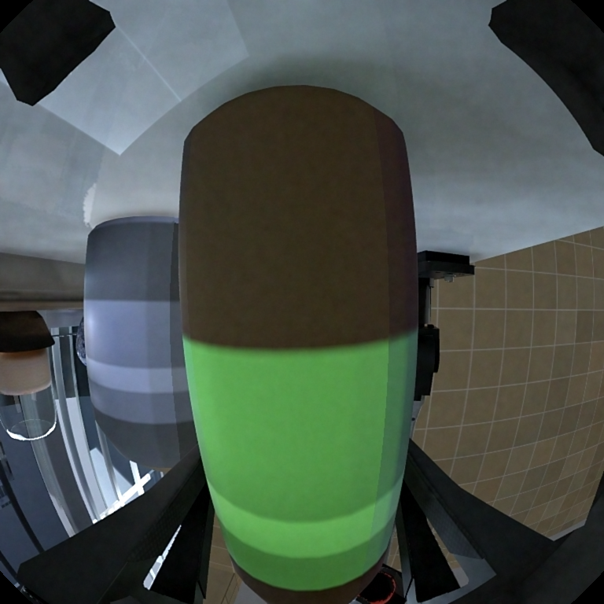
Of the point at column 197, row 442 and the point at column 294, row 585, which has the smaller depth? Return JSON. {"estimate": "point at column 294, row 585"}
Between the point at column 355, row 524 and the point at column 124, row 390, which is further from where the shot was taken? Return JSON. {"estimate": "point at column 124, row 390"}
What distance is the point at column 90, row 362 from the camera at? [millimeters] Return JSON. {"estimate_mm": 156}
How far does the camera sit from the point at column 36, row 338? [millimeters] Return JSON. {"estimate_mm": 271}
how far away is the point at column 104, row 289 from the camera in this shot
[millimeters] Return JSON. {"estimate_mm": 149}
